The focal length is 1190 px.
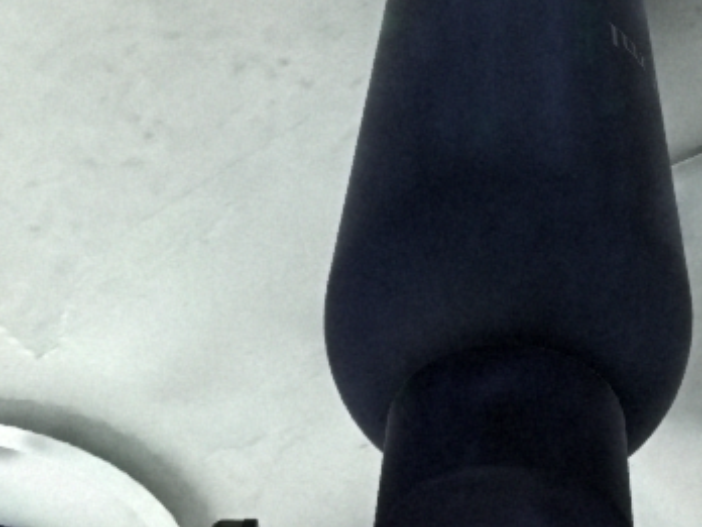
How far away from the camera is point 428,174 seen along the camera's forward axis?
0.22 m

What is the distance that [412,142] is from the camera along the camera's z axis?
0.23 metres

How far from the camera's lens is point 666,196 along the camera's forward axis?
233mm

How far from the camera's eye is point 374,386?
0.715 ft

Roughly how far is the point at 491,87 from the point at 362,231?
40 millimetres

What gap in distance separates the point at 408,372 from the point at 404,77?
2.89 inches

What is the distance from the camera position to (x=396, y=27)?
282 millimetres

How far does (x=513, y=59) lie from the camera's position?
243 mm

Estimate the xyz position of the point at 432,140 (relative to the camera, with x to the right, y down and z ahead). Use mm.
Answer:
(16, -24, 228)

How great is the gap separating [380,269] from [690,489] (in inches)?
5.31

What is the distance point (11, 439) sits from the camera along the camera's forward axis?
508 mm

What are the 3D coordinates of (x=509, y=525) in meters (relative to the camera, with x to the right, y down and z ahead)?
(0.025, 0.041, 0.190)

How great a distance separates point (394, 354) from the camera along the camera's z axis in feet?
0.69

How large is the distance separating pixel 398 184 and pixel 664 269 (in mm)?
52
